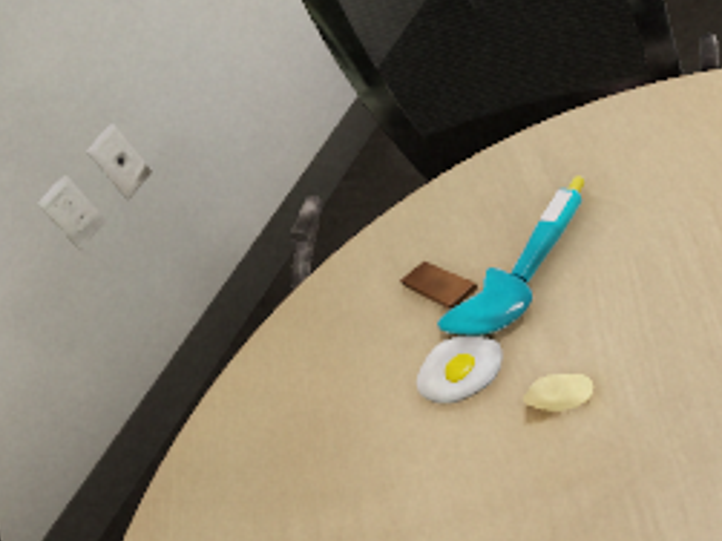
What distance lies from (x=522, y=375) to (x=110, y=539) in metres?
1.416

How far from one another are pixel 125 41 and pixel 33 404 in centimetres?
68.5

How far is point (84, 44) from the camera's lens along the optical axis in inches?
80.33

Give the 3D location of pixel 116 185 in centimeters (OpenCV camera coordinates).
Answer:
(-44.2, -16.1, 209.6)

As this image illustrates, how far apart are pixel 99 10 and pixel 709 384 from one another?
1.607 metres

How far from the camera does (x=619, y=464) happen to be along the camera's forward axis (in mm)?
737

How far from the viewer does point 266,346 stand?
1040 mm

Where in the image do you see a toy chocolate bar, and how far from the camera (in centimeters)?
(450, 294), 94.7 centimeters

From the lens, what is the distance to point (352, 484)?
2.809 ft

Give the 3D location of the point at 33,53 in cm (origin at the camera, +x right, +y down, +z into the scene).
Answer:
(-55.3, -38.0, 196.3)

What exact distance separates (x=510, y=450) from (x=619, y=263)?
19.6 cm

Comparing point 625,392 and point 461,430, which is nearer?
point 625,392

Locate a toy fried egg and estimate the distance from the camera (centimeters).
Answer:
[447, 369], 87.9 centimeters

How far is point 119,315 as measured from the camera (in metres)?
2.115

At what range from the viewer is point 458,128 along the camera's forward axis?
1.497 m

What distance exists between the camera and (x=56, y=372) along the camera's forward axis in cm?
201.8

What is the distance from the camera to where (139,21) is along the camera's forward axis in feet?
6.986
